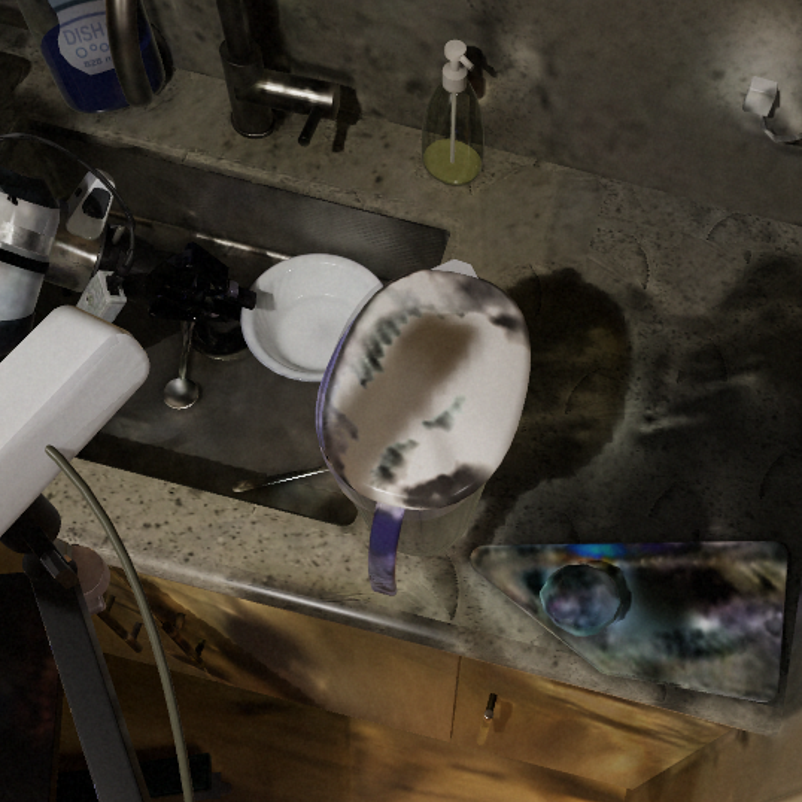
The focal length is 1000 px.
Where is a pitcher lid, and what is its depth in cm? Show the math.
Position in the image: (441, 424)
Edges: (338, 354), (521, 415)
Size in the image = √((521 − 338)² + (415 − 354)²) = 193 px
Physical size ≈ 15.0 cm
Depth = focal length × physical size / size in the image = 1000 × 15.0 / 193 = 77.7 cm
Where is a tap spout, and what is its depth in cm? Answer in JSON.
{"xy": [125, 5], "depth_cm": 82.2}
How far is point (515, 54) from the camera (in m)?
1.060
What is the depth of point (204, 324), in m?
1.277
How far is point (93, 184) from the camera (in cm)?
104.1
